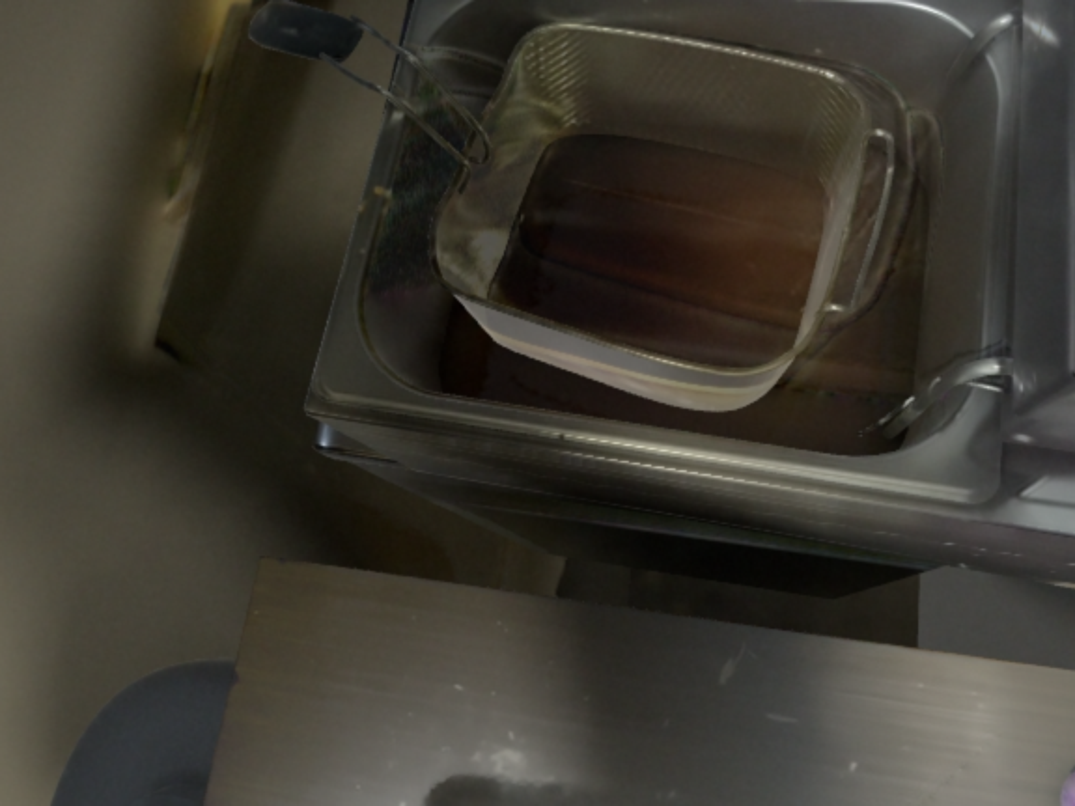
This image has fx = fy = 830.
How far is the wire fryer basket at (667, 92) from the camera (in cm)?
47.5
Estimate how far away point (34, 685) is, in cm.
154.2
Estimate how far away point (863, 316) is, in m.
0.495
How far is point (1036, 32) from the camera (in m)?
0.343
